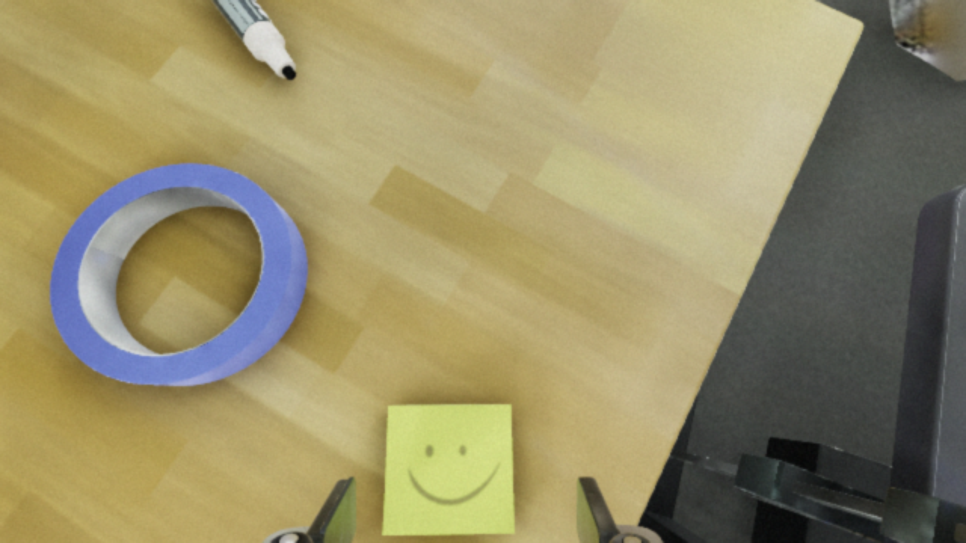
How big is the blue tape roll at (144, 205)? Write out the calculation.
Actual size ~ 10.3 cm
Edge pixels: (95, 199), (257, 360)
Apparent size = sqrt((257 - 95)**2 + (360 - 199)**2) = 228 px
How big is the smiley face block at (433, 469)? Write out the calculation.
Actual size ~ 5.2 cm
Edge pixels: (386, 469), (512, 469)
Apparent size = 512 - 386 = 126 px
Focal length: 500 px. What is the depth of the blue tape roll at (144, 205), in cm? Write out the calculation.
Depth = focal length * actual size / apparent size = 500 * 10.3 / 228 = 22.6 cm
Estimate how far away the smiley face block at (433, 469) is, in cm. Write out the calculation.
Depth = focal length * actual size / apparent size = 500 * 5.2 / 126 = 20.6 cm
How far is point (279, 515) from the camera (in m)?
0.21
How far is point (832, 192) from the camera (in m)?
1.02
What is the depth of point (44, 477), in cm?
21.5
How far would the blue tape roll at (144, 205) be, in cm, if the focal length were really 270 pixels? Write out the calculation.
Depth = focal length * actual size / apparent size = 270 * 10.3 / 228 = 12.2 cm
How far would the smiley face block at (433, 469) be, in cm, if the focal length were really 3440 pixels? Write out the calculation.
Depth = focal length * actual size / apparent size = 3440 * 5.2 / 126 = 142.0 cm
